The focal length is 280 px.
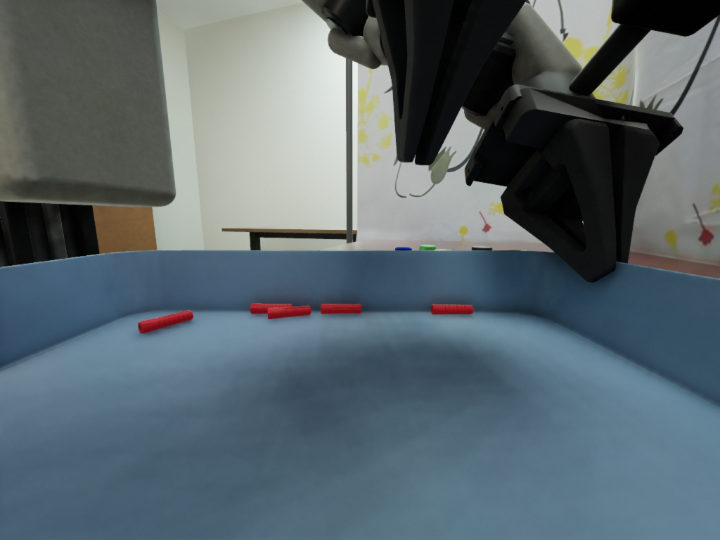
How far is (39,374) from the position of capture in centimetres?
10.7

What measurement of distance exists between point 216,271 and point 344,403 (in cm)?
13.1

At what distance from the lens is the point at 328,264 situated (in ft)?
0.592

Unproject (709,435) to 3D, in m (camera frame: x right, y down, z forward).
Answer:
(0.095, 0.045, 0.077)

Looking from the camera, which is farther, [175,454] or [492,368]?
[492,368]

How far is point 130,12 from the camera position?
1.061ft

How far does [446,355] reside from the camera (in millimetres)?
123

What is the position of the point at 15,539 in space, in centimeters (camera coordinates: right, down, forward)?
(-6.3, 4.9, 5.2)

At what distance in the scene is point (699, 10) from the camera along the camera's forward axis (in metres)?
0.124

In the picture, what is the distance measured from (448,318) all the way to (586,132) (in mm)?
119

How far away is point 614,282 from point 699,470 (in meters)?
0.087

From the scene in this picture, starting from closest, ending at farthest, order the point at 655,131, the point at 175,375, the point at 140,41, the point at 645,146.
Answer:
the point at 175,375
the point at 645,146
the point at 655,131
the point at 140,41

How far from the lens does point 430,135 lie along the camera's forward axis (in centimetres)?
10.3

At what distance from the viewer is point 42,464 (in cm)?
6.8

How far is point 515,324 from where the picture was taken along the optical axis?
0.524 feet

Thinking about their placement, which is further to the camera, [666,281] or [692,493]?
[666,281]

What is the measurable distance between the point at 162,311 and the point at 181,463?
5.48 inches
